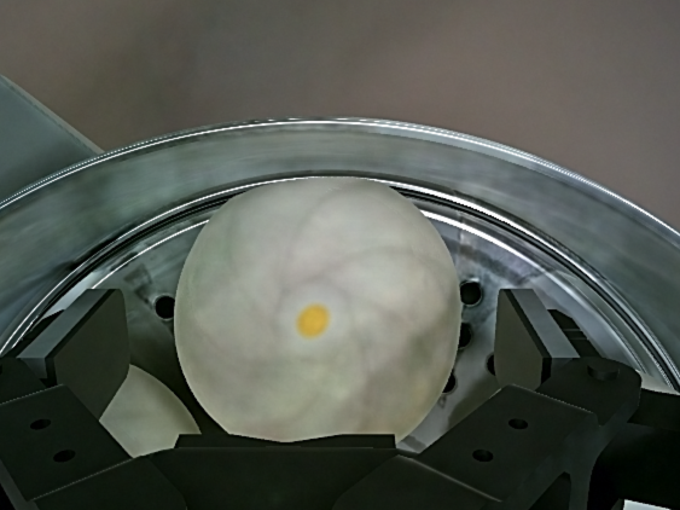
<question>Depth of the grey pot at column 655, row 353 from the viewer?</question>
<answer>About 20.1 cm</answer>
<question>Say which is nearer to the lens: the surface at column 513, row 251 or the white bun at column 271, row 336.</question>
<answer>The white bun at column 271, row 336</answer>
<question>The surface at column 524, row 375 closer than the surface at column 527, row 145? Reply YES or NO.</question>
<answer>YES</answer>
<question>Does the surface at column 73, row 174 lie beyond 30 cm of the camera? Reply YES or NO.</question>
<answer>NO</answer>
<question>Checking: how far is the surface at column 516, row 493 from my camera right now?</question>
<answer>About 7.6 cm</answer>
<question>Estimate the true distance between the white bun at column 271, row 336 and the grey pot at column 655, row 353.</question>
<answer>About 11.6 cm</answer>
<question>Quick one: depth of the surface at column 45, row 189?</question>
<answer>About 12.9 cm</answer>
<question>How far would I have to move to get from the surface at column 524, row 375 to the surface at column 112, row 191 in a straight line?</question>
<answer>About 9.8 cm</answer>
